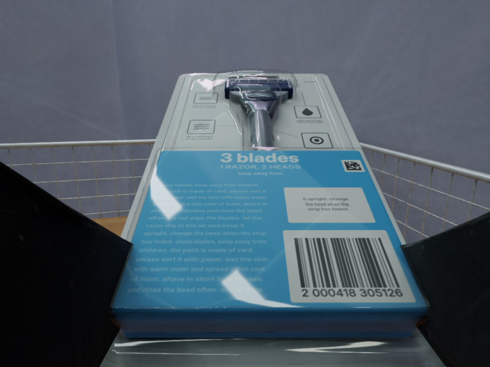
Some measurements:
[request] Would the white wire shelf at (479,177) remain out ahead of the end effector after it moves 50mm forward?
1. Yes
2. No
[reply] 1
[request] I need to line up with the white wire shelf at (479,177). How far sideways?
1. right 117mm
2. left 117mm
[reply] 1
